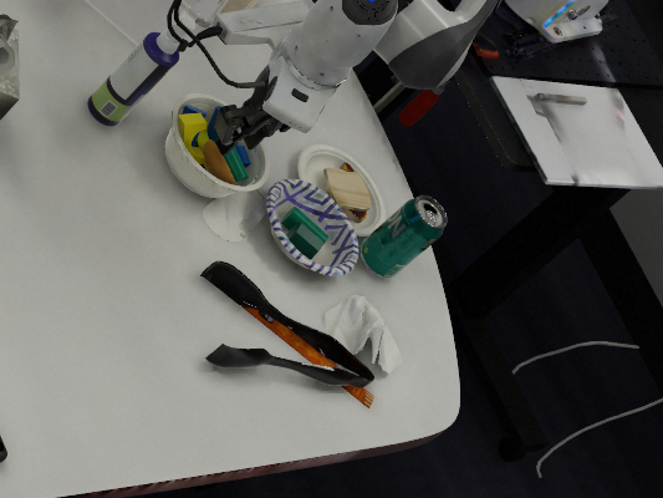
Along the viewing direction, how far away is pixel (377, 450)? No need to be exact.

Somewhere near 311 cm.

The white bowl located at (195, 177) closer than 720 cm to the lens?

yep

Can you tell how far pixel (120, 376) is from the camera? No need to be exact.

That's 287 cm.

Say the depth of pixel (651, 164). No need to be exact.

Somewhere near 363 cm.

